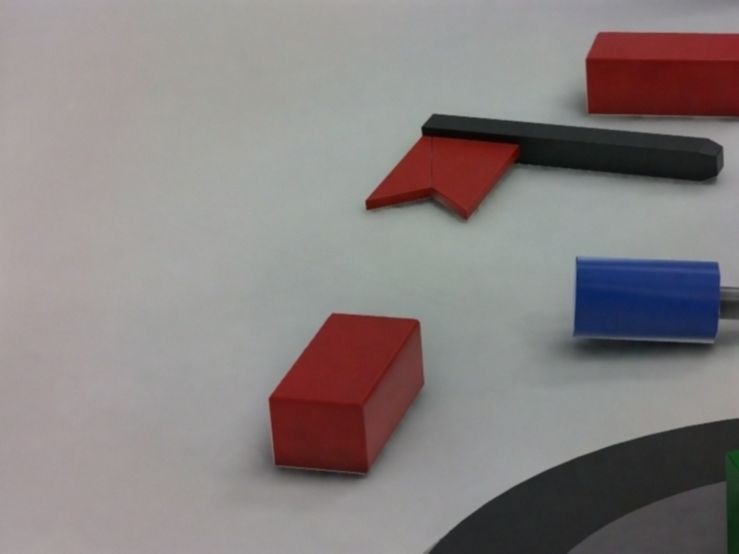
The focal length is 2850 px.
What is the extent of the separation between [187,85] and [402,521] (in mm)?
253

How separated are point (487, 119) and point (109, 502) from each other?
0.188 meters

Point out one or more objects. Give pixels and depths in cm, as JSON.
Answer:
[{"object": "brick", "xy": [361, 379], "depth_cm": 56.4}, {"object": "flag", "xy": [467, 175], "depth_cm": 68.7}]

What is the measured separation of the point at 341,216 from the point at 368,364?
116mm

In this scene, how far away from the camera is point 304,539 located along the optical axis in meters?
0.541

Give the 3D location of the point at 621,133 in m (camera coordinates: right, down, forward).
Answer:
(0.061, -0.035, 0.694)

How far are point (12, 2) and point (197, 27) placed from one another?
2.61 inches

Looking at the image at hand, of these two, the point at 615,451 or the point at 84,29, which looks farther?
the point at 84,29

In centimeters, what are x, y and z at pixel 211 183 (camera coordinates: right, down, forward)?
(-3.9, -2.3, 70.6)

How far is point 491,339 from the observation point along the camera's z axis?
0.615 meters

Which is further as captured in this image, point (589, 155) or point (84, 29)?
point (84, 29)

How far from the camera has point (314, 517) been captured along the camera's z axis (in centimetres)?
54.8

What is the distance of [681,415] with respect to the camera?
0.576 m

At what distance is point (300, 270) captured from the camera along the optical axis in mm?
654

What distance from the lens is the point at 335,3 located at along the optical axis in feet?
2.705

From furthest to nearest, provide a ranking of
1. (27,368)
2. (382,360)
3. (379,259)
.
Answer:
(379,259) → (27,368) → (382,360)

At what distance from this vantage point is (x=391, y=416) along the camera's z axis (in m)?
0.573

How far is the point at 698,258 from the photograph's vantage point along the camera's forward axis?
645 mm
